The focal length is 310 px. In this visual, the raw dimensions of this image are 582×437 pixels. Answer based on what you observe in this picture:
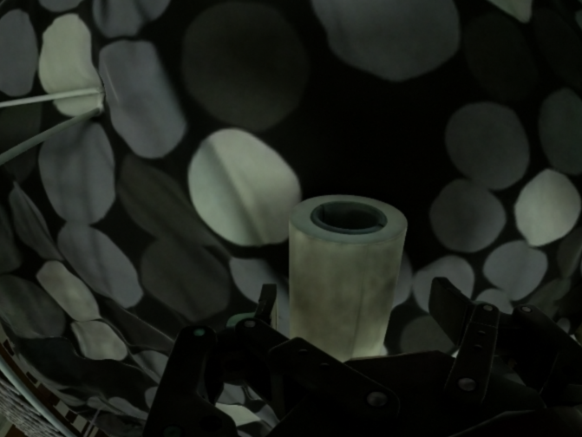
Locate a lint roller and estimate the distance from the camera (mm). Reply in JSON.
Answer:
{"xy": [361, 261], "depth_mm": 130}

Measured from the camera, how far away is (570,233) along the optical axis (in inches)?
5.80

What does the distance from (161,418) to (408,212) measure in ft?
0.549

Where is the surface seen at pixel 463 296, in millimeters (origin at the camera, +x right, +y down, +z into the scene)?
(80, 36, 124)

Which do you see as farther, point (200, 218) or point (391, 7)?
point (200, 218)

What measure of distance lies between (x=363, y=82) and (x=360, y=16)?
3.8 cm

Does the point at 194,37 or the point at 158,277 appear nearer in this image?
the point at 194,37

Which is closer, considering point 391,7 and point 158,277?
point 391,7

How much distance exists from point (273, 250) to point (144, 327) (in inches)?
7.74

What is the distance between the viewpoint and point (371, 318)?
0.146 m

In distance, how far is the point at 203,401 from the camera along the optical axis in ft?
0.226

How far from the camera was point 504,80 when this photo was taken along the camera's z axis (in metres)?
0.130

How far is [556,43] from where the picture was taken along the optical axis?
0.375 feet

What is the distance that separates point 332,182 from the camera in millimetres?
191

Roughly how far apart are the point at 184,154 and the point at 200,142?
13 mm

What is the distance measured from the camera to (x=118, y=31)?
0.150 m

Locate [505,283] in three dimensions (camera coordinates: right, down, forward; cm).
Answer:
(16.1, 4.9, 18.9)

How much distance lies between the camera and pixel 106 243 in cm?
22.7
